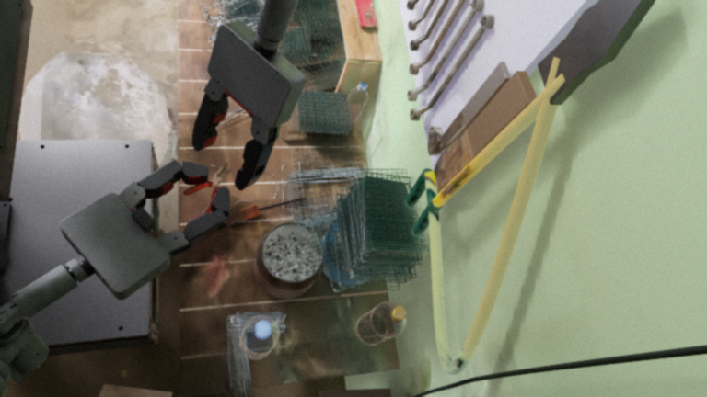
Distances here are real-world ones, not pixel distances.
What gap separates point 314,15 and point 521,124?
0.87 m

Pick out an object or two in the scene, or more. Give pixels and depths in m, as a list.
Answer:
- spanner (411,95): 0.879 m
- red hook rail (364,21): 1.162 m
- red handled pliers (214,179): 1.058 m
- clear plastic bottle (250,348): 0.880 m

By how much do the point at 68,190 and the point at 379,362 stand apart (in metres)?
0.86

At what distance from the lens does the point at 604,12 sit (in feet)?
1.49

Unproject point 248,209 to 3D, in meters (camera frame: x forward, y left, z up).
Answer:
(1.103, 0.235, -0.026)

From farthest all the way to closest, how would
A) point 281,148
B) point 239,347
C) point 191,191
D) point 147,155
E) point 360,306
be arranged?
point 147,155
point 281,148
point 360,306
point 191,191
point 239,347

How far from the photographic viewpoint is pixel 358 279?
2.980ft

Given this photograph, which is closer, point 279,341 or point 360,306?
point 279,341

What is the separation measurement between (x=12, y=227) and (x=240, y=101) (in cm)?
69.2

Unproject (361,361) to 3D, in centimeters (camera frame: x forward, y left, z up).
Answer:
(106.0, -1.7, -35.0)

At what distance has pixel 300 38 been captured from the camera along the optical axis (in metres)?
1.27

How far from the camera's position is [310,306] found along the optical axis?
108.0 centimetres

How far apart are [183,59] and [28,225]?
0.54 meters

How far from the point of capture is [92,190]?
1.24m

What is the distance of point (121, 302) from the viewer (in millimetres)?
1160

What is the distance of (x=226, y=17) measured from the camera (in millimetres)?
1230

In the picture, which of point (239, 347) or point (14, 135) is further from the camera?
point (239, 347)

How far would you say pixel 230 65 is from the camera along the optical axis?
0.89 m
